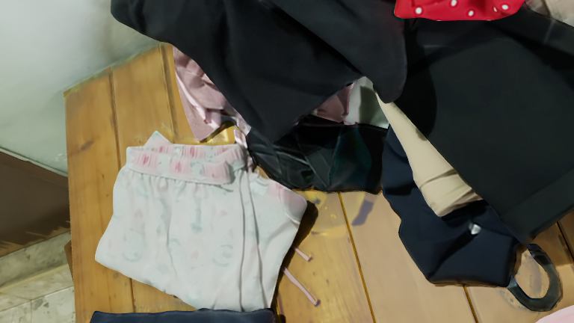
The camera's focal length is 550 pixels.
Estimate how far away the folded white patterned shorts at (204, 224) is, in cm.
65.9
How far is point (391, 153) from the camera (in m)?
0.568
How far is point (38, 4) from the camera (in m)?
0.720
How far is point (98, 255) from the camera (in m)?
0.720
